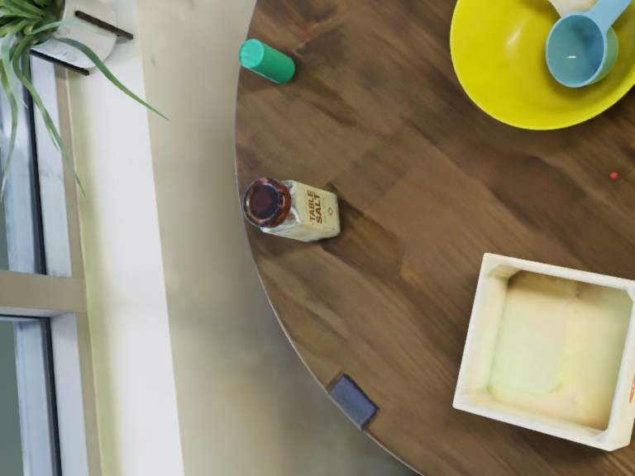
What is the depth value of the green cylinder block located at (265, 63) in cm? 96.3 centimetres
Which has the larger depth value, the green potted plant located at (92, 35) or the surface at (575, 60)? the green potted plant located at (92, 35)
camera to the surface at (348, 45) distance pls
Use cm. 98.1 centimetres
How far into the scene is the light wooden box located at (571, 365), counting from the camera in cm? 83.0 centimetres
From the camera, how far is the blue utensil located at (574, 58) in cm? 85.7 centimetres
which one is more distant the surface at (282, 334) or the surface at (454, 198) the surface at (282, 334)
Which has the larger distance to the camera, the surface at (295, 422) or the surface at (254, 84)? the surface at (295, 422)
